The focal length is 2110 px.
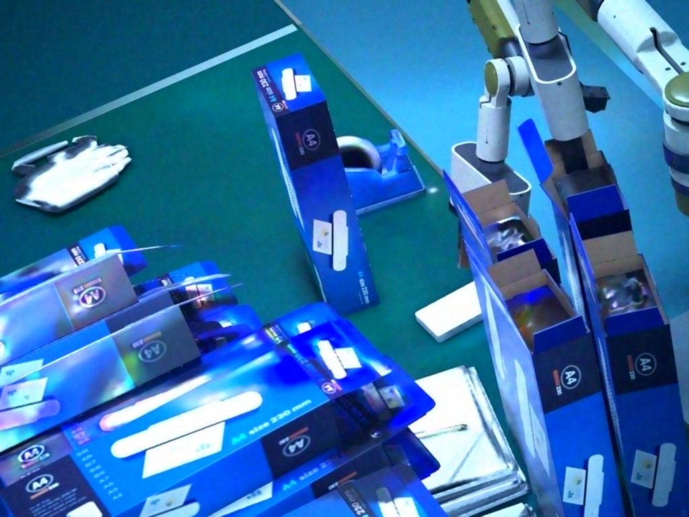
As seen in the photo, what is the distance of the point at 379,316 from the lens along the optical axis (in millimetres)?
2965

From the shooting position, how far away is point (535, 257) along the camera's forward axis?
2392mm

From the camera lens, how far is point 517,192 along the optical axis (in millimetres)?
2767

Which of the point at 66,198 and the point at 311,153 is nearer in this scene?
the point at 311,153

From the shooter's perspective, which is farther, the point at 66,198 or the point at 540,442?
the point at 66,198

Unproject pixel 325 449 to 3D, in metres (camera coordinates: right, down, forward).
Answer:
(-0.022, 0.214, 2.372)

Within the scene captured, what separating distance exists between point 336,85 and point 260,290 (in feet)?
1.647

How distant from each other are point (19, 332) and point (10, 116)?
989mm

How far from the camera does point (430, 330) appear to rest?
2901 mm

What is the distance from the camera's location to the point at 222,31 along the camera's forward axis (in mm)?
3632

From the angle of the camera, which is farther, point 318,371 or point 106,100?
point 106,100

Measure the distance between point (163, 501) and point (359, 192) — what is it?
3.083 ft

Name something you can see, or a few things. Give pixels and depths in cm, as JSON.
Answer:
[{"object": "white glove", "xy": [44, 188], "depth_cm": 334.6}, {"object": "flat blue carton", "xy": [262, 394], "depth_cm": 237.0}]

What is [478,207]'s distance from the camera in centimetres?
250.5

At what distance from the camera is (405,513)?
2280 millimetres

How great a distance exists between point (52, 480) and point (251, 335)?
0.345m

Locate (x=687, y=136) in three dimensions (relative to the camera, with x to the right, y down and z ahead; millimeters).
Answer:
(334, -118, 2061)

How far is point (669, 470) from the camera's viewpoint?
2431 mm
